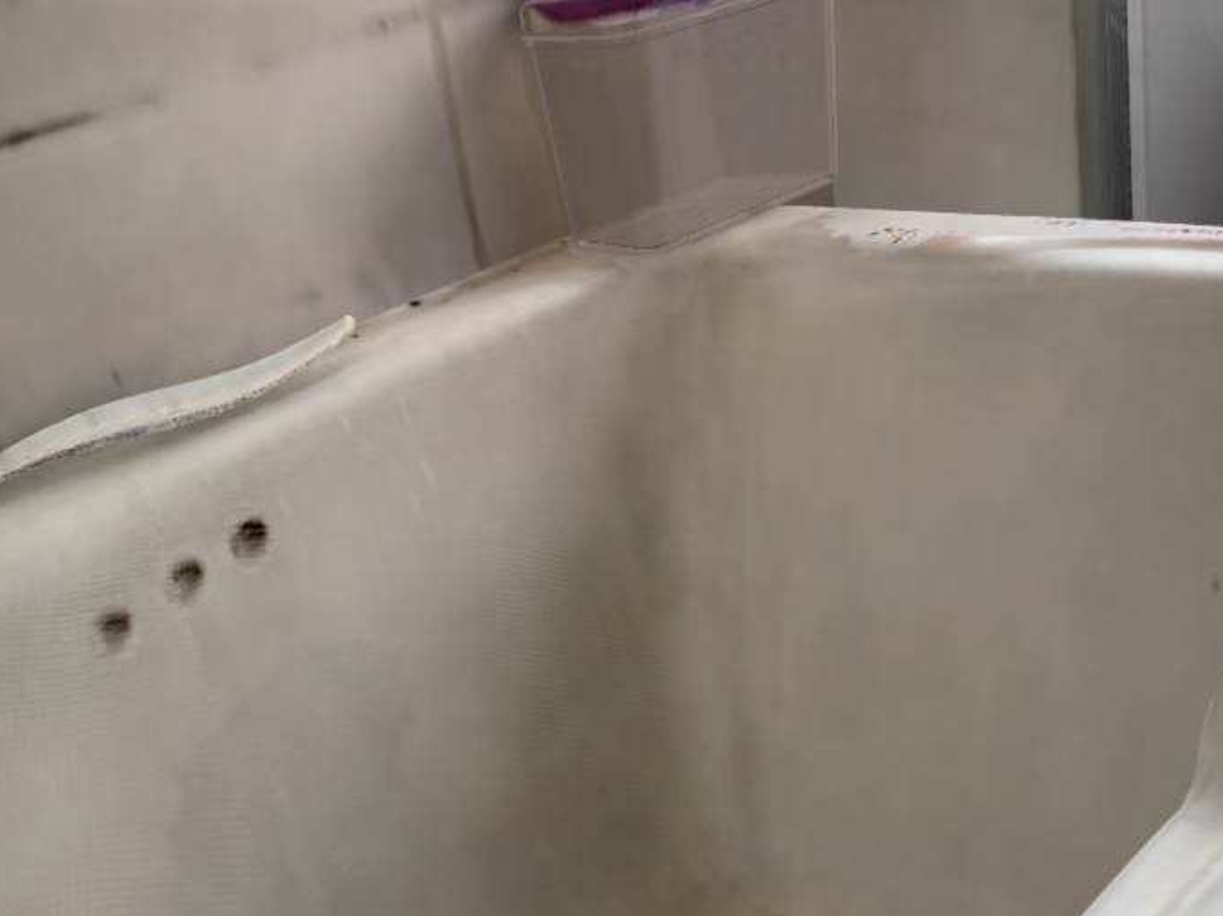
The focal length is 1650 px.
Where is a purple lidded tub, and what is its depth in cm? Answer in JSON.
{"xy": [754, 89], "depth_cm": 58.6}
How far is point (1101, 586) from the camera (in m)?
0.521
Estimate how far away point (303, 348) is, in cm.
50.8
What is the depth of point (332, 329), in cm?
51.4
